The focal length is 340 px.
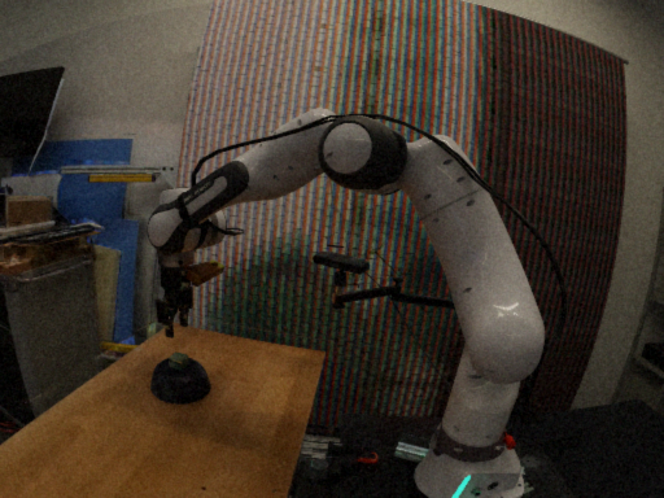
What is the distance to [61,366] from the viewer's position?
107.1cm

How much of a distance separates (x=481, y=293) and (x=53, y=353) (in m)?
1.553

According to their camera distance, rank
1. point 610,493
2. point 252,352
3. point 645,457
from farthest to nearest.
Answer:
point 252,352 → point 645,457 → point 610,493

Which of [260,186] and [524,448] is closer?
[260,186]

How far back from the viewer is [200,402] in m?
0.735

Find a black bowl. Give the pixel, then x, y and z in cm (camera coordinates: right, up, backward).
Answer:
(165,383), at (-40.9, -32.9, -70.9)

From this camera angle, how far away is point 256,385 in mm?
858

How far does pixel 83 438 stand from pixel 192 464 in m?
0.254

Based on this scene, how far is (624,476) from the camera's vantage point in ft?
1.484

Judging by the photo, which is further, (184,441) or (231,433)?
(231,433)

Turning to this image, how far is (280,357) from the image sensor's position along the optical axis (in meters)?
1.043

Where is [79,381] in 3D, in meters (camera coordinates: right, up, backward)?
(-1.193, -0.629, -1.187)

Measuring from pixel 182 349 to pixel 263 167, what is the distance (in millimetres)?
742

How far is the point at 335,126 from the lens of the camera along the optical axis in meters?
0.428

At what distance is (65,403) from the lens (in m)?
0.570

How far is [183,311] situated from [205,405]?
0.243 meters

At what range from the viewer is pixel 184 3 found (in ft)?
4.864

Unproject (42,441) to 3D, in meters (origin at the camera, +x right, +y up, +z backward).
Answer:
(-0.606, -0.403, -0.431)
